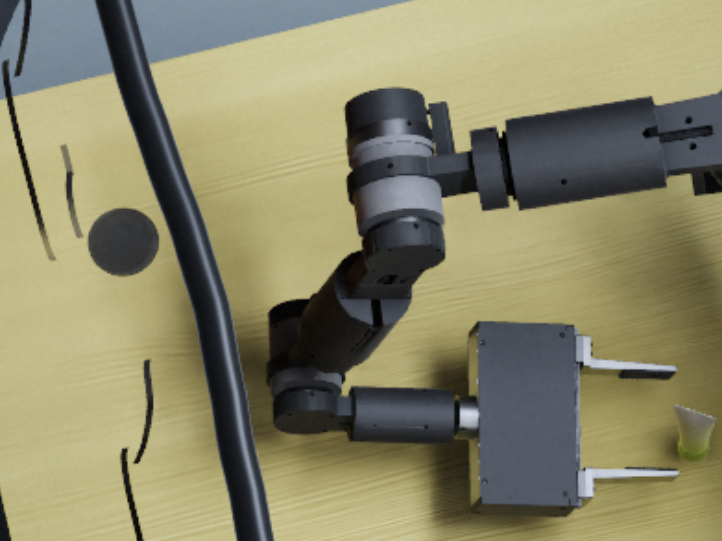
Operator: How far away does the spot at pixel (250, 342) sit from the point where this was shot (centimeters)?
Robot: Roughly 454 centimetres from the viewpoint.
Operator: Camera-to-spot at pixel (418, 381) range (centimeters)?
Robot: I'd estimate 453 centimetres.
Operator: Work out how far the spot at pixel (562, 445) is from the camera's viewpoint. Measure in centimeters.
Robot: That's 441 centimetres.
Operator: Length of the straight line joining the spot at pixel (322, 216) and the spot at pixel (89, 469) (centimeters)?
Robot: Roughly 30 centimetres in a straight line.
Operator: So how far away from us is the spot at pixel (407, 324) in this picture (centimeters)?
Robot: It's roughly 454 centimetres from the lens.
